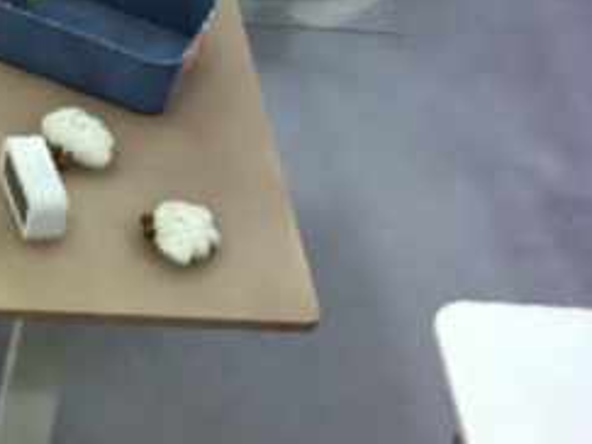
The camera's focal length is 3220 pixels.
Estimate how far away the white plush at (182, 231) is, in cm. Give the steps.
Physical size: about 9.4 cm
Opposite edges: (141, 231), (216, 231)
Size in the image = 216 - 141 = 75 px
Depth = focal length * physical size / size in the image = 3220 * 9.4 / 75 = 403.6 cm
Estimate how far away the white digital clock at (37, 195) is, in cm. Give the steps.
Physical size: about 14.0 cm
Opposite edges: (15, 136), (53, 238)
Size in the image = sqrt((53 - 15)^2 + (238 - 136)^2) = 109 px
Depth = focal length * physical size / size in the image = 3220 * 14.0 / 109 = 413.6 cm
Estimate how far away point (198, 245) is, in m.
3.96
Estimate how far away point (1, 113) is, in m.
4.16
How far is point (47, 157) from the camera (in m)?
3.99
